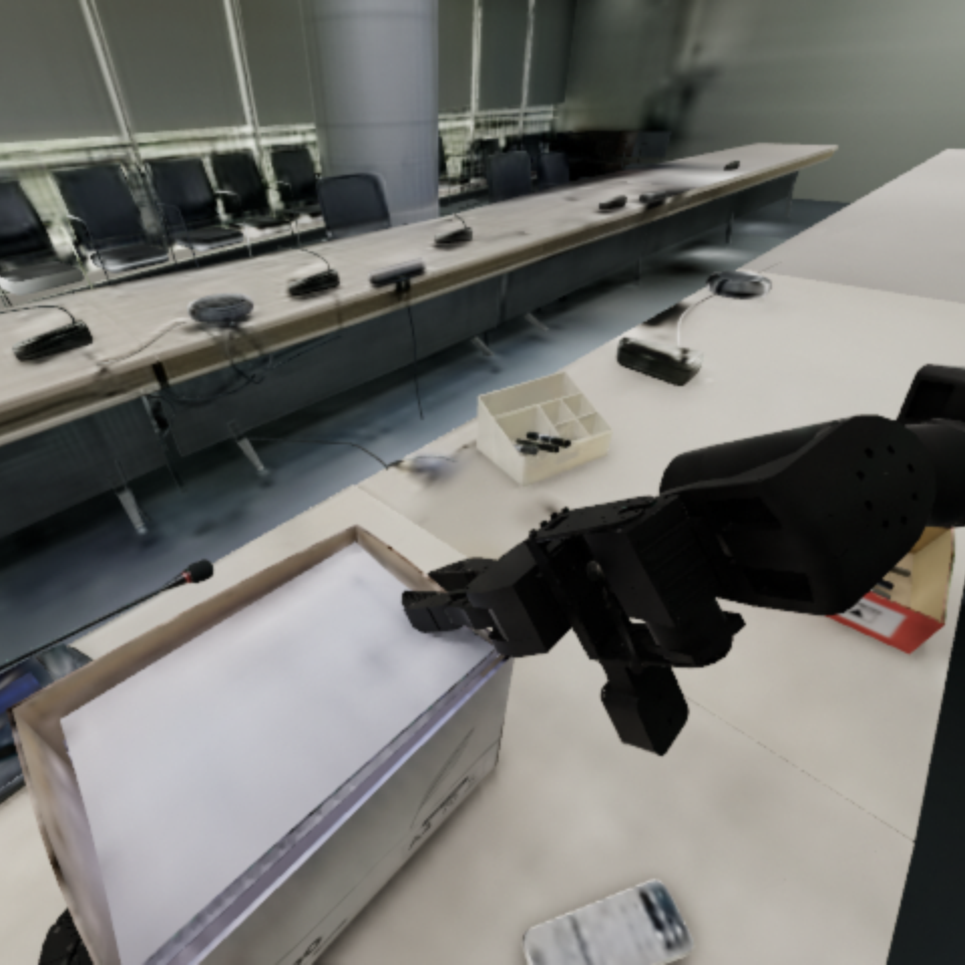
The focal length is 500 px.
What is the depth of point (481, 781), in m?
0.54
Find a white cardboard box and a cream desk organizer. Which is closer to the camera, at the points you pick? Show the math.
White cardboard box: at (306, 925), depth ≈ 37.2 cm
Cream desk organizer: at (559, 415), depth ≈ 103.6 cm
Depths: 37.2 < 103.6
Answer: white cardboard box
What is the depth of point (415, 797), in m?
0.41
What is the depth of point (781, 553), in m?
0.25
